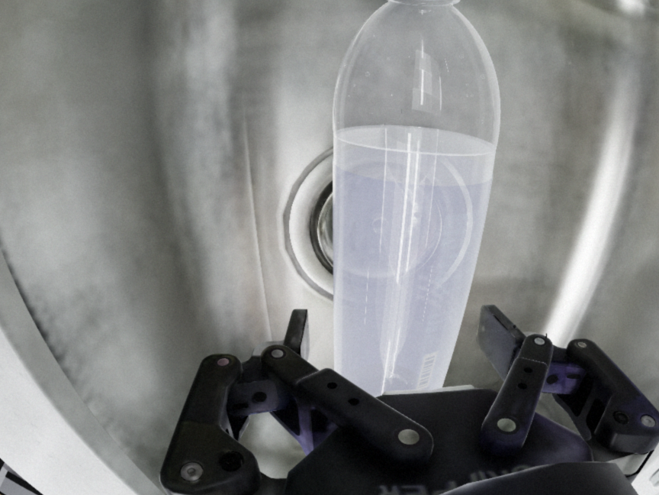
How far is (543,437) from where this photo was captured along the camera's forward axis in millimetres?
68

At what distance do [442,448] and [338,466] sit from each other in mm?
26

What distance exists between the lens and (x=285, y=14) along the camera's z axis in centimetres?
14.6

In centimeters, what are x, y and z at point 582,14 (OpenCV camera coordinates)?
(14.8, -14.1, 12.9)

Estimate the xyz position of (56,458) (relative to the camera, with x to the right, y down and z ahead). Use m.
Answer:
(-0.113, 0.085, 0.088)

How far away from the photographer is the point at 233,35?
150 millimetres

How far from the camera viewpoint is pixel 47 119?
0.070 metres

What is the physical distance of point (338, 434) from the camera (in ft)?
0.257

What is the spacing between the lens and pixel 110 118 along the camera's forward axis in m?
0.103

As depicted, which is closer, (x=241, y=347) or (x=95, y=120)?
(x=95, y=120)

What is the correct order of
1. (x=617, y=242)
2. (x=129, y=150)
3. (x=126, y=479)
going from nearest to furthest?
(x=126, y=479)
(x=129, y=150)
(x=617, y=242)

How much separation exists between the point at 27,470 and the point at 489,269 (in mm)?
331

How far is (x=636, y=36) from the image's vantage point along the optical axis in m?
0.119

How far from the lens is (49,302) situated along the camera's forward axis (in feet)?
0.244

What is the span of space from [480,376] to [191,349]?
236 mm

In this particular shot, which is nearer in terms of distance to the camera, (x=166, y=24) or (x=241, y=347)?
(x=166, y=24)

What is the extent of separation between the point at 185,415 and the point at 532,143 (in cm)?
21.4
